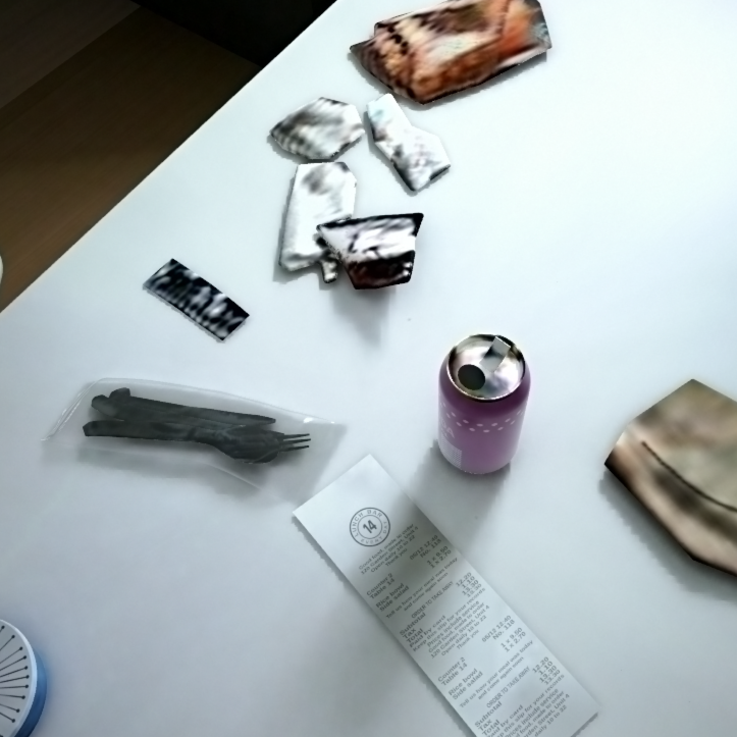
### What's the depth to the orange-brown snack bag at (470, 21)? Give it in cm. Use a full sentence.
From where the picture was taken, the orange-brown snack bag at (470, 21) is about 91.6 cm away.

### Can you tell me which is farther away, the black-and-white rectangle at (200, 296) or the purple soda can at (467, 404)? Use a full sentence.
Depth comparison of the black-and-white rectangle at (200, 296) and the purple soda can at (467, 404): the farther is the black-and-white rectangle.

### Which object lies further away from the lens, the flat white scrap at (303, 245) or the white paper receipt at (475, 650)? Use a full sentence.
From the camera's viewpoint, the farther of the flat white scrap at (303, 245) and the white paper receipt at (475, 650) is the flat white scrap.

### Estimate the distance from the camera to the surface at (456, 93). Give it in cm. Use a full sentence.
Judging by eye, the surface at (456, 93) is 88.3 cm from the camera.

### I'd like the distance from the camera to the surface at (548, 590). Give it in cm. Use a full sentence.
The depth of the surface at (548, 590) is 60.2 cm.

